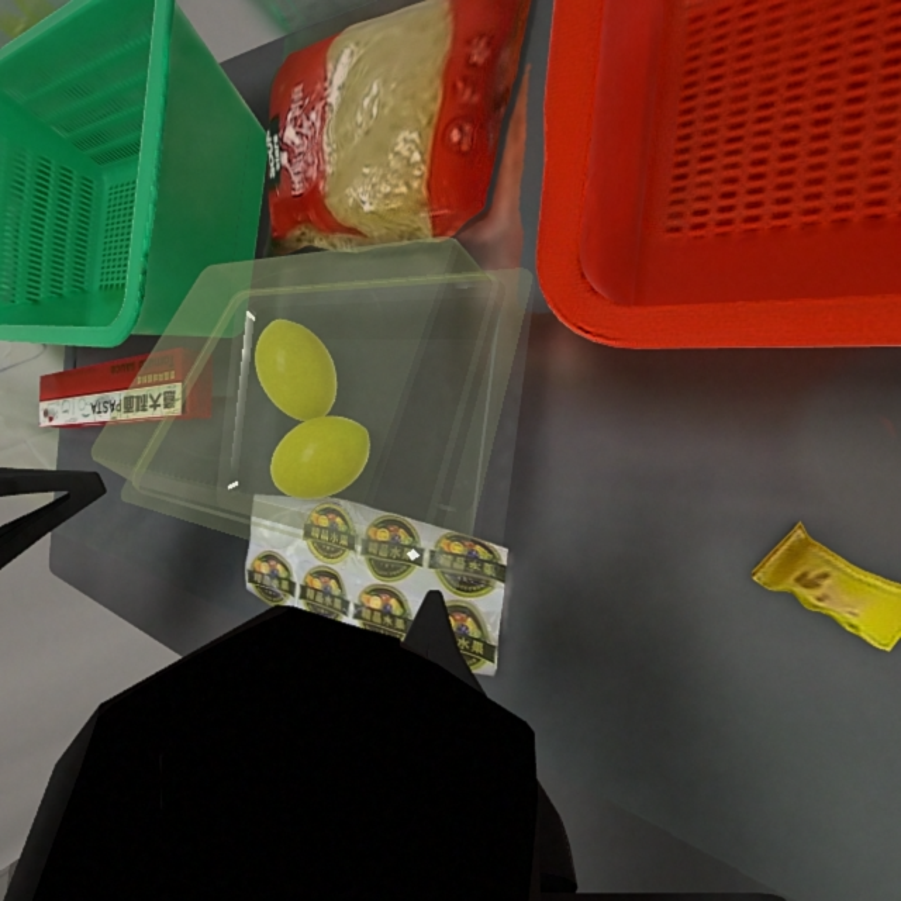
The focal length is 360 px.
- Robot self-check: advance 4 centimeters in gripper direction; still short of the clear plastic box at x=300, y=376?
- Yes
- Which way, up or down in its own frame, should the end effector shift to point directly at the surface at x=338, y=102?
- You'd move up.
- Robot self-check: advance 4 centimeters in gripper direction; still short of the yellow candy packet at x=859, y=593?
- No
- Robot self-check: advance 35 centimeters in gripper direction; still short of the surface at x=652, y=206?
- No
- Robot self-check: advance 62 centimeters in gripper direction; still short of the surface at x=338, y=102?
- No
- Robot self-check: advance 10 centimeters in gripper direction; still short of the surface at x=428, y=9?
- Yes
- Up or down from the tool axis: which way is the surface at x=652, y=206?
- Go up.
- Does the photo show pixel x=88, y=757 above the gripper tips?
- No.
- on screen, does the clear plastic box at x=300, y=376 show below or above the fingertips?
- In the camera image, the clear plastic box at x=300, y=376 is above the fingertips.
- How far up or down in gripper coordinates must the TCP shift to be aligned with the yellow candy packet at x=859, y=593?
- Move 2.7 centimeters down.
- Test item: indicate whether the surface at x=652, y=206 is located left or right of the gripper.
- My answer: right.
